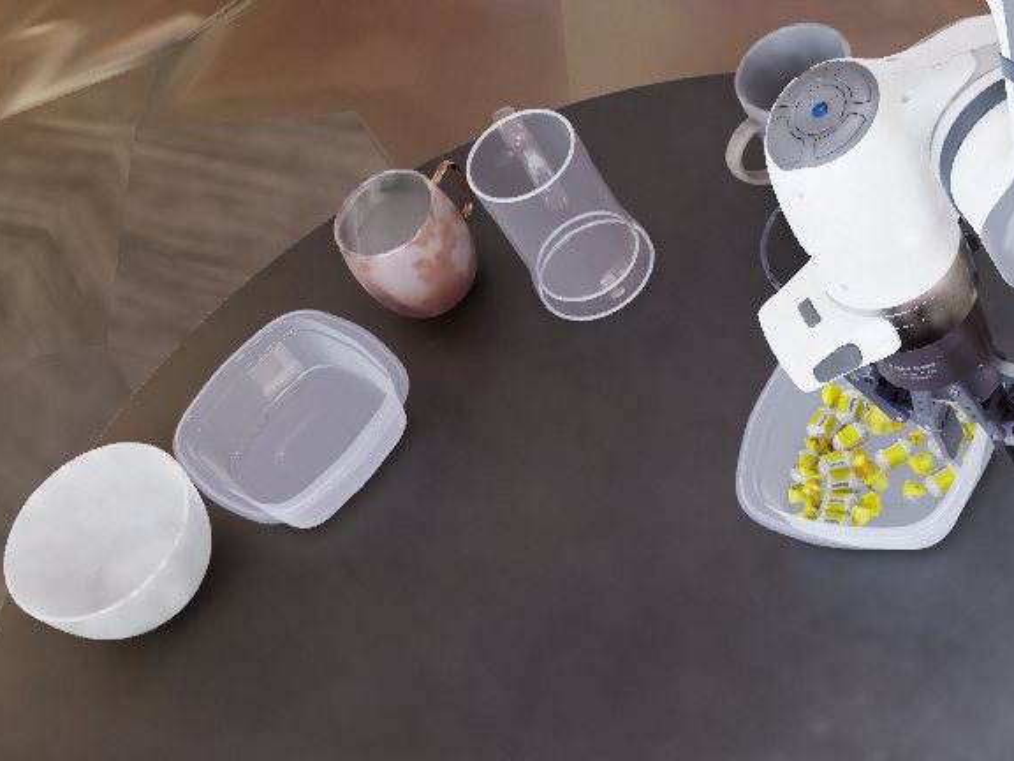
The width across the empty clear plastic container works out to 0.18 meters.
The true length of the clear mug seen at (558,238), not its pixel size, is 0.17 meters.
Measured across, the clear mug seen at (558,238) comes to 0.08 meters.
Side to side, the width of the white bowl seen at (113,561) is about 0.16 meters.
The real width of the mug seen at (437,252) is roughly 0.10 meters.
